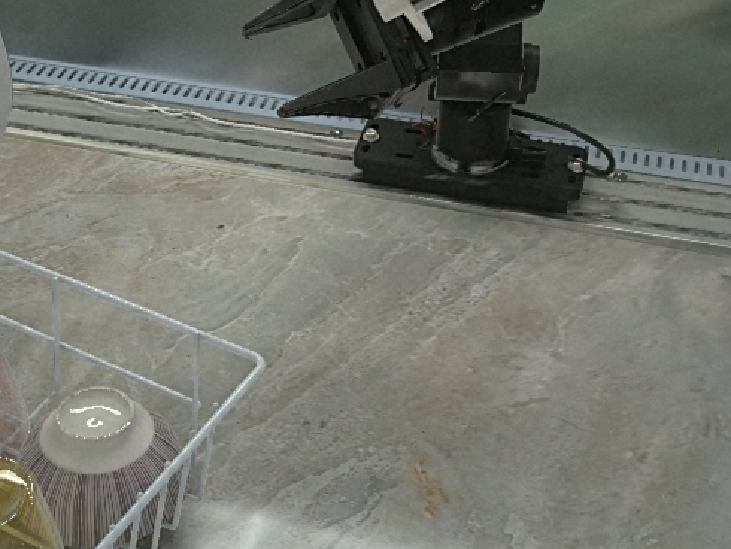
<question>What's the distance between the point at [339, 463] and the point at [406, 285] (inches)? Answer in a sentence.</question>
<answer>Between the point at [339, 463] and the point at [406, 285], the distance is 7.7in.</answer>
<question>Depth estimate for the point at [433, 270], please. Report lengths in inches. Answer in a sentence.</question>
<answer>Seen from the camera, the point at [433, 270] lies at a depth of 40.8in.</answer>
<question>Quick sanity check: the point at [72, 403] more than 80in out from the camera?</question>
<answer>nope</answer>
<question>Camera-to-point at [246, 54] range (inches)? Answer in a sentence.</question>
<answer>The point at [246, 54] lies at roughly 51.0in from the camera.</answer>
